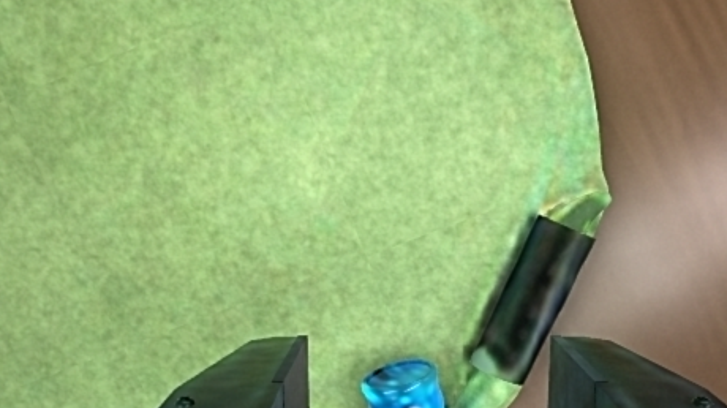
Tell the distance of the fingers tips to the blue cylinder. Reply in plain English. 4.5 centimetres.
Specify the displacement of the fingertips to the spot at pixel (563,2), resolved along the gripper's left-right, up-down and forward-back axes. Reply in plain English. 3.9 centimetres to the right, 8.7 centimetres up and 6.0 centimetres forward in the hand's frame.
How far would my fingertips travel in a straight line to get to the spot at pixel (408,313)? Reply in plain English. The gap is 6.2 centimetres.
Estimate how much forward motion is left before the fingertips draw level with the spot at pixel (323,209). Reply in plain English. Around 6.1 centimetres to go.
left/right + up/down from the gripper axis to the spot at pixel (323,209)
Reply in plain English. Roughly 2.8 centimetres to the left and 3.0 centimetres up.
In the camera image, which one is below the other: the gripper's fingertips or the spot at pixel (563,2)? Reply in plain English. In the camera image, the gripper's fingertips are below the spot at pixel (563,2).
